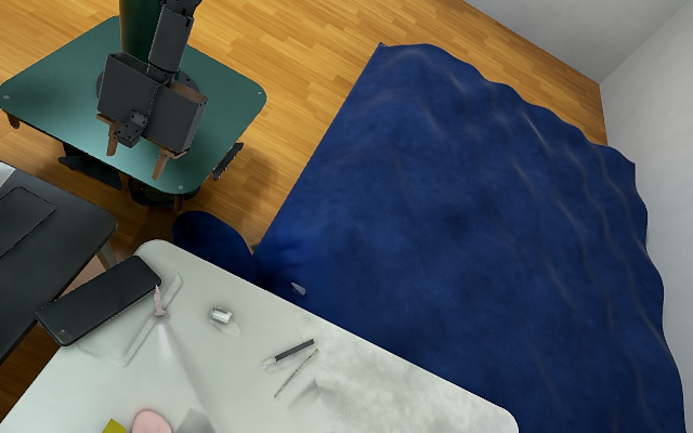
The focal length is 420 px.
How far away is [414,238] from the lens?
1.262m

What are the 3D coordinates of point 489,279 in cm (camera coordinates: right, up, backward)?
(44.3, -19.6, -128.7)

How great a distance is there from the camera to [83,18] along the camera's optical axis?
149.0cm

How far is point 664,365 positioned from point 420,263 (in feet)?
2.905

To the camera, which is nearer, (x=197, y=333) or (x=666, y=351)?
(x=197, y=333)

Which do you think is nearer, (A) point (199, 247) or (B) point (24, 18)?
(A) point (199, 247)

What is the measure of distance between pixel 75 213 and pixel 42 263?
108 millimetres

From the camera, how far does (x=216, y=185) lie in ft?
4.341

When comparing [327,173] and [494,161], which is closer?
[327,173]

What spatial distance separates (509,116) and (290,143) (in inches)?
40.02

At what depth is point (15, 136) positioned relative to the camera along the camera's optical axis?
3.815 feet

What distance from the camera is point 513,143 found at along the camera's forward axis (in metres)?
1.776

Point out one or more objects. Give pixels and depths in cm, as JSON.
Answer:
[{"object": "black phone", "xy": [87, 306], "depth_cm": 68.6}]

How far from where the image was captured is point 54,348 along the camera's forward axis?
3.069 ft

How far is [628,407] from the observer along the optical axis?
47.96 inches

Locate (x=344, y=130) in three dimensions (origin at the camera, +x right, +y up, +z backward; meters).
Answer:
(-0.006, 0.328, -1.586)

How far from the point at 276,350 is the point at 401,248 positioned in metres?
0.556

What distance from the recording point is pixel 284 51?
1823 mm
